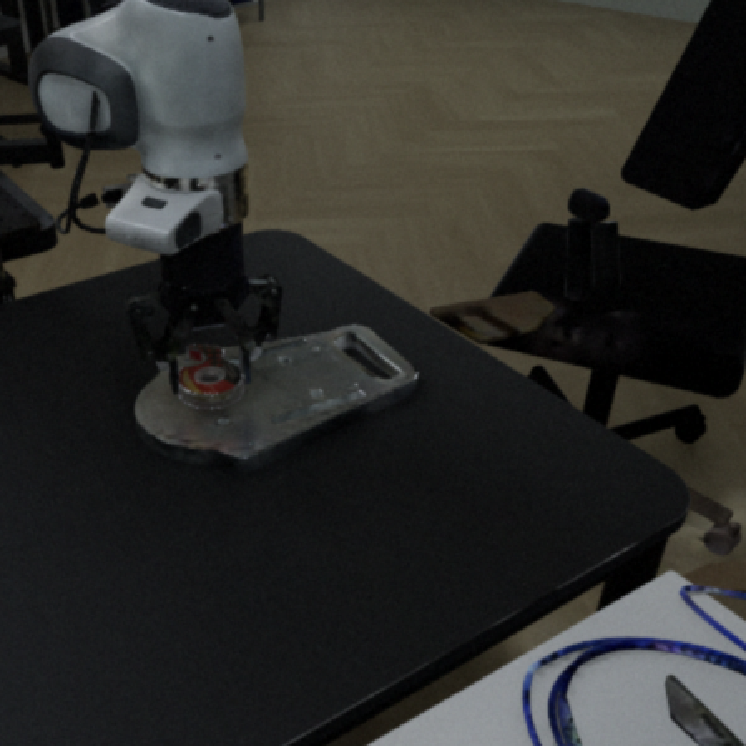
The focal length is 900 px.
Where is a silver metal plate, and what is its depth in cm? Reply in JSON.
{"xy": [284, 407], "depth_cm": 87.8}
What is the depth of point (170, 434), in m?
0.847
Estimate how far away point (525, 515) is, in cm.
77.2
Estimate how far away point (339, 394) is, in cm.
89.4
